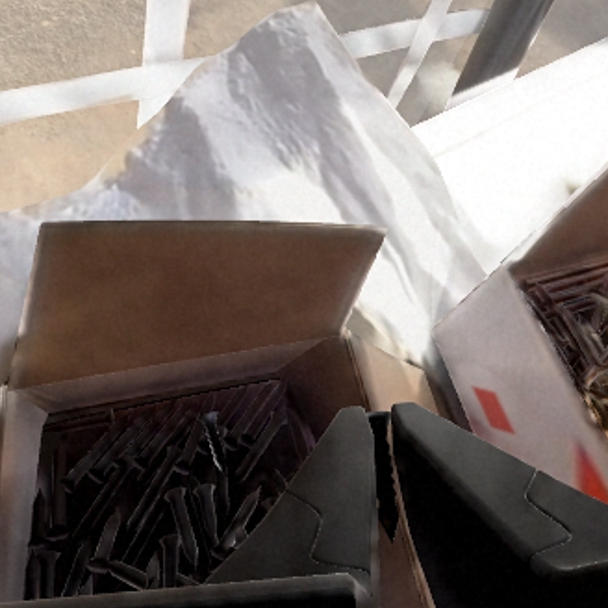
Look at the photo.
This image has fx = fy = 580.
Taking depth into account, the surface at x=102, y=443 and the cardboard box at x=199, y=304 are 6 cm apart.
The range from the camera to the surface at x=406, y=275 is 22 cm.
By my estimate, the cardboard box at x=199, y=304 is 12 cm from the camera.
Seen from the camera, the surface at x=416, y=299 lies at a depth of 22 cm.
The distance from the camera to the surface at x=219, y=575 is 6 cm.
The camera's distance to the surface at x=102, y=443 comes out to 16 cm.
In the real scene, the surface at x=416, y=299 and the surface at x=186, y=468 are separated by 11 cm, point to point.
